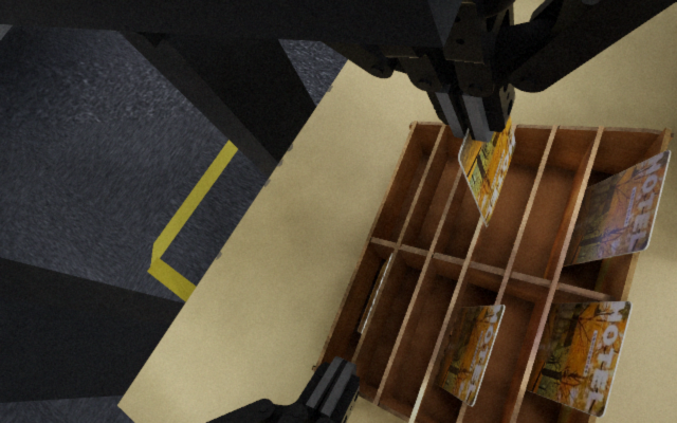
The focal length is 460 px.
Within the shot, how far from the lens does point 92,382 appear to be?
0.729m

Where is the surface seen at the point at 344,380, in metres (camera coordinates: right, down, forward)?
(0.003, 0.099, 0.270)

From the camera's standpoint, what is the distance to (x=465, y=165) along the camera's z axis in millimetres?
200

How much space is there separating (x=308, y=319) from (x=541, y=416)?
0.201m

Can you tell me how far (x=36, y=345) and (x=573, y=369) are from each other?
64.3cm

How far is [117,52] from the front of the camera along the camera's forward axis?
166.8 centimetres

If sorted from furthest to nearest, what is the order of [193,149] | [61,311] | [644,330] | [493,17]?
[193,149] → [61,311] → [644,330] → [493,17]

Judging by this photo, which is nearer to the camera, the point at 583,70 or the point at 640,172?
the point at 640,172

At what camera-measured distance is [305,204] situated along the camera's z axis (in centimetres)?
44.7

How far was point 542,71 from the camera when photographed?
0.138 meters

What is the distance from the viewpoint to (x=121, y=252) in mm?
1381

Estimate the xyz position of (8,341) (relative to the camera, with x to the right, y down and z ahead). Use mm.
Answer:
(-405, 159, 568)

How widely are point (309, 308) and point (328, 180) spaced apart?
0.405ft

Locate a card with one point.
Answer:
(481, 181)

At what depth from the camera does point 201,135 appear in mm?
1445

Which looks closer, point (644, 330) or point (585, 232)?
point (585, 232)

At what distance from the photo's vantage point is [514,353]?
29.7 centimetres

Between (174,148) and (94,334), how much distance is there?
0.874m
